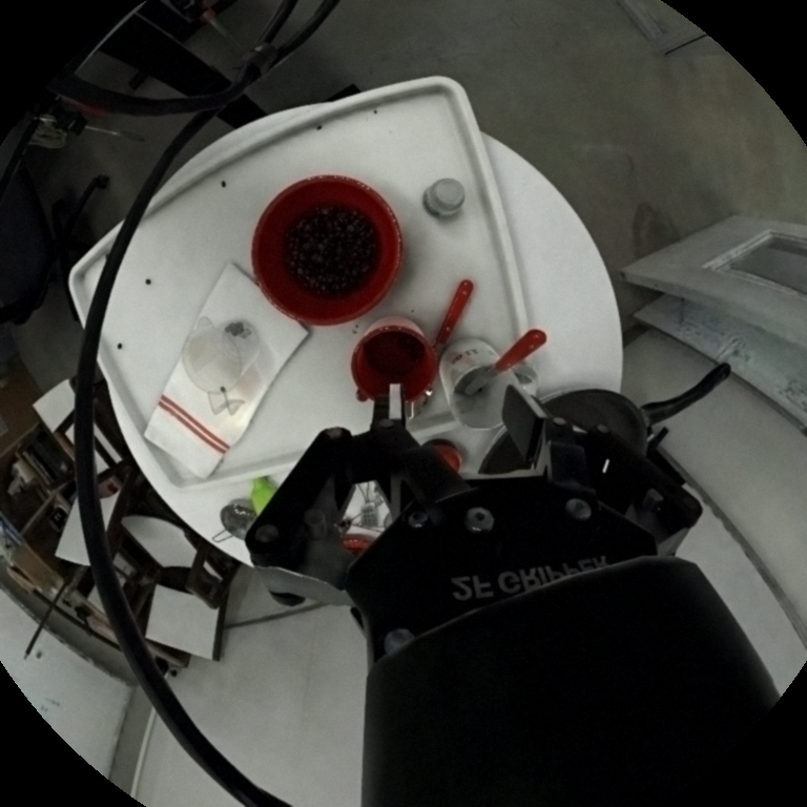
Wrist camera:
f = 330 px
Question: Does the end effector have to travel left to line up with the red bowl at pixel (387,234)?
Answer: yes

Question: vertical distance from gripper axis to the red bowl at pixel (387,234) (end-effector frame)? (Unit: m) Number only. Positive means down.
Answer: -0.092

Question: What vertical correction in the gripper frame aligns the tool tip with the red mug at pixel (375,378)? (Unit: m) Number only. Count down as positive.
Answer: 0.078

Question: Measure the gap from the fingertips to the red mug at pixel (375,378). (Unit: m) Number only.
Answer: 0.244

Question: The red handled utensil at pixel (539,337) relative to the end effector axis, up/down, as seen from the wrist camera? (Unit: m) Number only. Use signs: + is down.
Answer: -0.014

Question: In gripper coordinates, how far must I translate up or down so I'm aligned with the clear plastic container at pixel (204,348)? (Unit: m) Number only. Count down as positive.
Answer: 0.026

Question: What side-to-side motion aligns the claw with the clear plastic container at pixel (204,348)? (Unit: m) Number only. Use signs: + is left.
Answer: 0.273

